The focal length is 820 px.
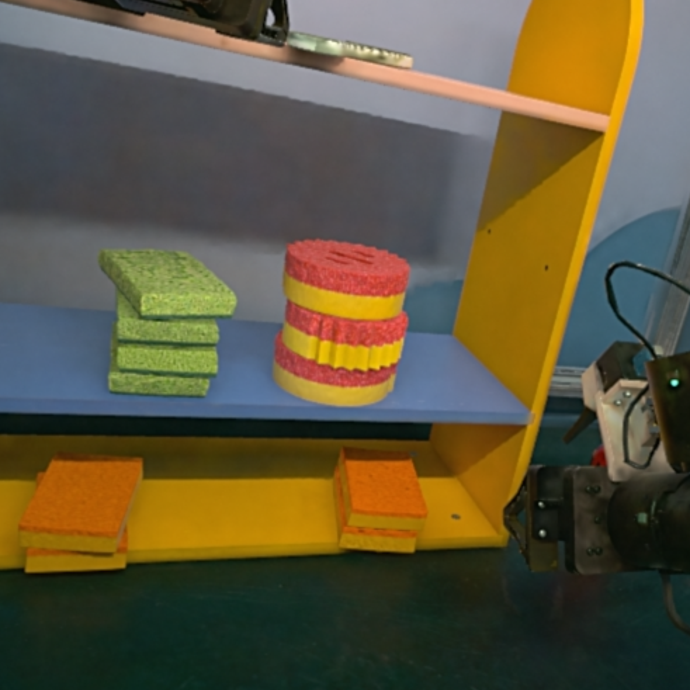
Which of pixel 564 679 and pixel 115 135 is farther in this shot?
pixel 115 135

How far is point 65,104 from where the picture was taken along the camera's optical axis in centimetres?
82.8

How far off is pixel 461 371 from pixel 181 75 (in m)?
0.393

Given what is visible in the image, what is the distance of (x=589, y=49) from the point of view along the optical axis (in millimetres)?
671

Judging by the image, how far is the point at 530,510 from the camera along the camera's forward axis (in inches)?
19.81

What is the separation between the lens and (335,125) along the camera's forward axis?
0.889 metres

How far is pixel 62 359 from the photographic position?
0.683 m

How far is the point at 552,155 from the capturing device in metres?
0.717

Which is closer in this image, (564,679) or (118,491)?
(564,679)

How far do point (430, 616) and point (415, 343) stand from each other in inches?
11.71

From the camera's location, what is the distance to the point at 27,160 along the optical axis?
0.836 meters

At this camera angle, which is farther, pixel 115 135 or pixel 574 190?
pixel 115 135

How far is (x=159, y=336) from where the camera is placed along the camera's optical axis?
0.620 m

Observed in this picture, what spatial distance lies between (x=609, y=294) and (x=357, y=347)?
0.258 metres

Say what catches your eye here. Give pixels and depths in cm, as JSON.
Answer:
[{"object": "round sponge", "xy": [307, 337], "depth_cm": 65.9}, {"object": "green cleaning sponge", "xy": [160, 291], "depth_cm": 61.1}, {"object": "orange cleaning sponge", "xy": [72, 513], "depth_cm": 64.4}]

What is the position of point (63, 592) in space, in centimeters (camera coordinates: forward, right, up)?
(63.8, -20.5, -18.6)

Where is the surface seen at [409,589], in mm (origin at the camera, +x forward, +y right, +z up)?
(690, 57, -210)

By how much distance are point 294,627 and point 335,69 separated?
0.408m
